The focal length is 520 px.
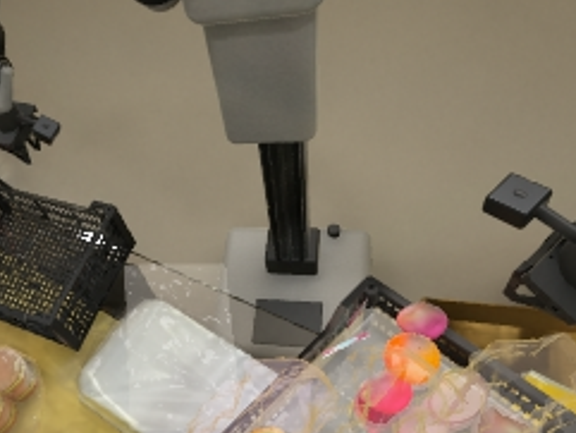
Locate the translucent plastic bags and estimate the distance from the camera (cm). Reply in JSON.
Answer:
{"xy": [103, 383], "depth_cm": 90.2}

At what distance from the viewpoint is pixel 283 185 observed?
4.307 feet

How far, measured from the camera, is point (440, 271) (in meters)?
1.906

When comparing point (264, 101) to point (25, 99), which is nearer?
point (264, 101)

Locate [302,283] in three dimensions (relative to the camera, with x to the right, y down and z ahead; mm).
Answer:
(32, 213, 1670)

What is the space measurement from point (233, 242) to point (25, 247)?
77.6 cm

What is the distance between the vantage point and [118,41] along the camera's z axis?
109.56 inches

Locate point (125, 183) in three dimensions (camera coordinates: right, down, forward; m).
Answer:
(-0.720, -0.152, 2.223)

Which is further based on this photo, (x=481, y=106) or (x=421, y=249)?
(x=481, y=106)

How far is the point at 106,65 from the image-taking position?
2683 millimetres

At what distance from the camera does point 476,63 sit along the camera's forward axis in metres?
2.446

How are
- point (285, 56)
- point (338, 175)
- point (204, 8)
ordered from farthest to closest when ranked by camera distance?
point (338, 175)
point (285, 56)
point (204, 8)

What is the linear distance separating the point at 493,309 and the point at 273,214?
2.175 ft

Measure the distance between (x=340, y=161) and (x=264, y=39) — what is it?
1389 millimetres

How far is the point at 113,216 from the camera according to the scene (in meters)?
1.000

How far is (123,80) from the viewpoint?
8.551ft

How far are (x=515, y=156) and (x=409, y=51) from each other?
2.225ft

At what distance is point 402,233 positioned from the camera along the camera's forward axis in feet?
6.562

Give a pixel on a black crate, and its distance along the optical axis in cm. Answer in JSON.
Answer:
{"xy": [51, 326], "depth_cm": 86.3}
